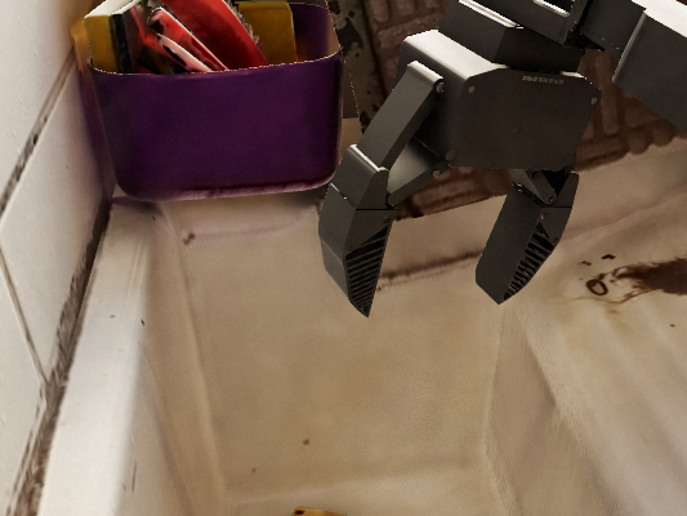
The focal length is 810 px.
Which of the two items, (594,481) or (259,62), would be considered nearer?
(594,481)

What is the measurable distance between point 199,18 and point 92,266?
0.171m

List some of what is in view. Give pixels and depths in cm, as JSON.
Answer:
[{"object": "purple basket", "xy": [218, 115], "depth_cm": 51.0}]

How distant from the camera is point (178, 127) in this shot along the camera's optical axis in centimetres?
51.2

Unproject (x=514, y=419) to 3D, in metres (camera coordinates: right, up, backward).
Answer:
(0.137, -0.129, -0.653)

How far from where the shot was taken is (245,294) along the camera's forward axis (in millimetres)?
632

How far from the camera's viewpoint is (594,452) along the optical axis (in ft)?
1.626

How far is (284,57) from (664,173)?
300 millimetres

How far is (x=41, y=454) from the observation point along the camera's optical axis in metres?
0.368

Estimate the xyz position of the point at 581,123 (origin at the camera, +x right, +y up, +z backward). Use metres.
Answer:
(0.112, 0.063, -0.385)

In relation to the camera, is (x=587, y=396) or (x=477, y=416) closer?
(x=587, y=396)

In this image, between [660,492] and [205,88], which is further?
[205,88]

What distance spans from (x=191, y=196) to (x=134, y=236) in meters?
0.050

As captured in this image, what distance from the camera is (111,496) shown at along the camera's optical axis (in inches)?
14.06

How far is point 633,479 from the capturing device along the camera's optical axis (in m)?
0.463

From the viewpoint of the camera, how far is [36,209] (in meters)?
0.404

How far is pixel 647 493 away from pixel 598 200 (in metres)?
0.245

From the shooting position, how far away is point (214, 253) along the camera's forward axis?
2.001ft
